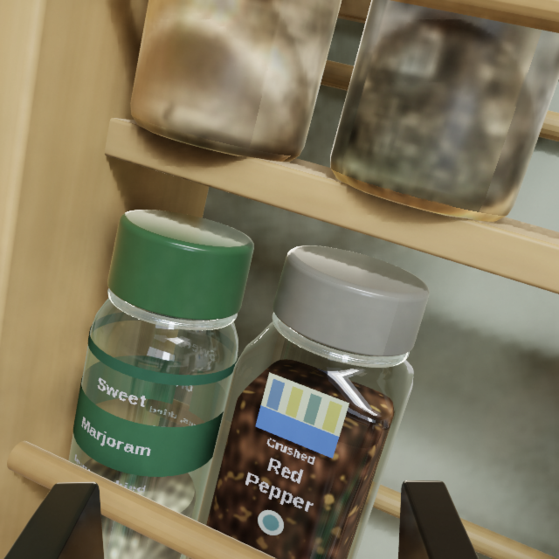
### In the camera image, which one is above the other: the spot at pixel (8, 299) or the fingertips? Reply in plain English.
In the camera image, the spot at pixel (8, 299) is above the fingertips.

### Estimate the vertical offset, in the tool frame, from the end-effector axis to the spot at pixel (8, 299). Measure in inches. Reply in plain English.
The gripper's vertical error to the spot at pixel (8, 299), expressed in its own frame, is 1.2 inches up.

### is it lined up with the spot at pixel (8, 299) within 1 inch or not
no

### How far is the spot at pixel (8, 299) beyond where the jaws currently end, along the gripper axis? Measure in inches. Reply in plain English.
The approach-axis offset between the TCP and the spot at pixel (8, 299) is 1.5 inches.

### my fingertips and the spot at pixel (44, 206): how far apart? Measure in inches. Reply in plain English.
The separation between the fingertips and the spot at pixel (44, 206) measures 3.2 inches.

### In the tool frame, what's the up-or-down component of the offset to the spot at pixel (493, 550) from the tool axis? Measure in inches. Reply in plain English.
Measured in the wrist cam image, the spot at pixel (493, 550)'s vertical distance from the end effector's aim line is 2.4 inches down.

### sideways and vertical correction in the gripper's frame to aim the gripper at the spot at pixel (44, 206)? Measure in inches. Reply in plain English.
The sideways and vertical offset from the gripper's axis to the spot at pixel (44, 206) is 1.9 inches left and 2.0 inches up.

